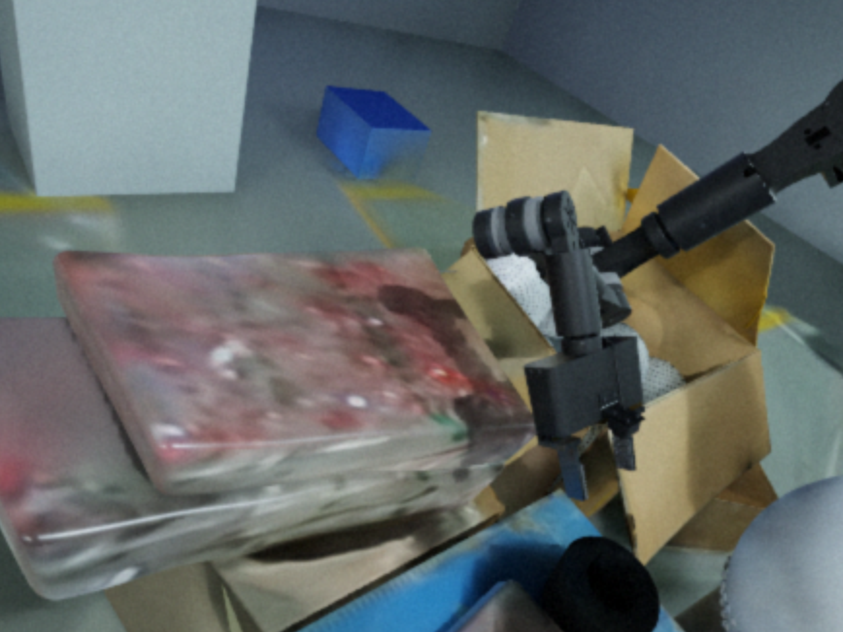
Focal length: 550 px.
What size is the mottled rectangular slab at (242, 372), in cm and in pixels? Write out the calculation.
Real size ≈ 49.6 cm
Edges: (97, 374), (502, 369)
Size in the image = √((502 - 97)² + (374 - 369)²) = 405 px
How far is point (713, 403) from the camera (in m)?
1.14
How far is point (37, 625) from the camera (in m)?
1.07
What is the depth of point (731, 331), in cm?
133.8
